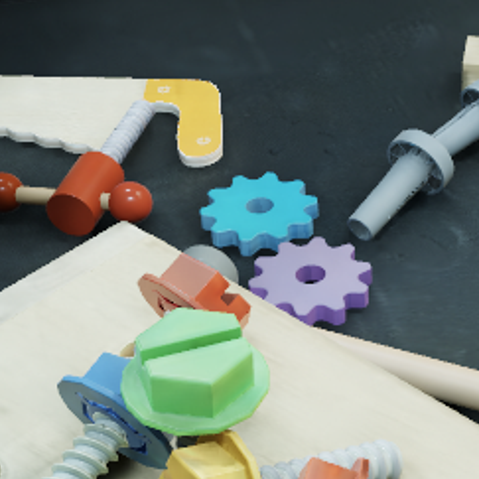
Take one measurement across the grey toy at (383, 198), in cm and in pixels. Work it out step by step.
Actual size ≈ 5.9 cm
Endpoints: (351, 231), (439, 142)
Apparent size = √((439 − 351)² + (231 − 142)²) = 125 px
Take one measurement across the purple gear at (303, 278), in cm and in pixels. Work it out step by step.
Actual size ≈ 5.4 cm
Endpoints: (254, 265), (368, 295)
Apparent size = √((368 − 254)² + (295 − 265)²) = 118 px
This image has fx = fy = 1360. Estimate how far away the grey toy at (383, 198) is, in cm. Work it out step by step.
Distance = focal length × actual size ÷ apparent size = 1360 × 5.9 ÷ 125 = 64.2 cm
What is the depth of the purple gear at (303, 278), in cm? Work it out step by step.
Distance = focal length × actual size ÷ apparent size = 1360 × 5.4 ÷ 118 = 62.2 cm
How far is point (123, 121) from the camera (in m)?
0.68
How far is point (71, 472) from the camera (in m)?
0.32
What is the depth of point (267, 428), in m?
0.35
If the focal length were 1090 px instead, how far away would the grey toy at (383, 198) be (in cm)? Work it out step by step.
Distance = focal length × actual size ÷ apparent size = 1090 × 5.9 ÷ 125 = 51.4 cm
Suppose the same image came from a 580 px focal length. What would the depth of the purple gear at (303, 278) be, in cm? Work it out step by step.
Distance = focal length × actual size ÷ apparent size = 580 × 5.4 ÷ 118 = 26.5 cm
